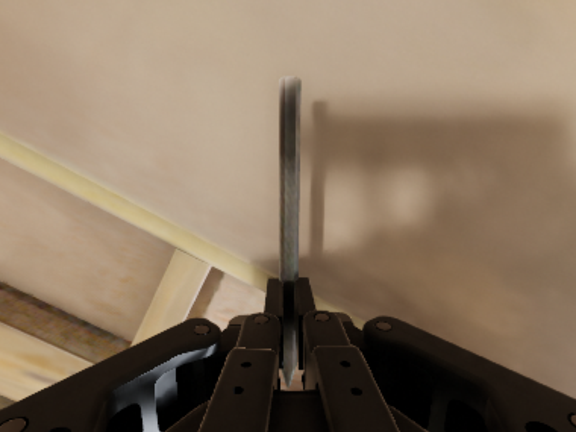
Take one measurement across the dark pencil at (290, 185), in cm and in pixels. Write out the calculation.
True size ≈ 13.2 cm
Edge pixels: (290, 76), (290, 385)
Size in pixels = 385 − 76 = 309 px
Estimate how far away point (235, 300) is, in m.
0.249
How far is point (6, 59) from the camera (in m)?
0.172
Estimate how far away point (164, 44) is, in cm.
17.0
